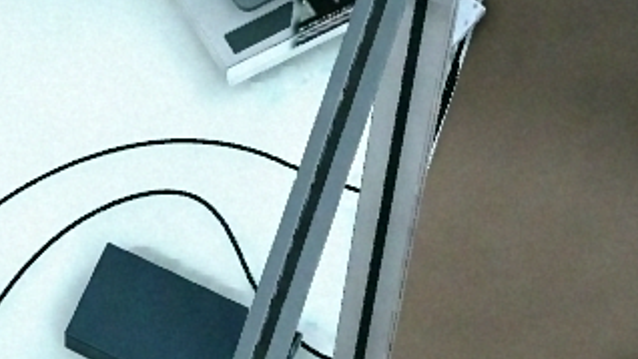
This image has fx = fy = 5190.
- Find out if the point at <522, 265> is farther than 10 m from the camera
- no
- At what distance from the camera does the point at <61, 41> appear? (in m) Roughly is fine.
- 4.6 m
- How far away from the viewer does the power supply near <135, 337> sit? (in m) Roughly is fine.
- 4.5 m
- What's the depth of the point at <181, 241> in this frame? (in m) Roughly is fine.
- 4.6 m
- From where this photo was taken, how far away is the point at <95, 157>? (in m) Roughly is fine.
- 4.6 m
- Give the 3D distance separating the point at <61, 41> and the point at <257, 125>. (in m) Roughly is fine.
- 0.2 m
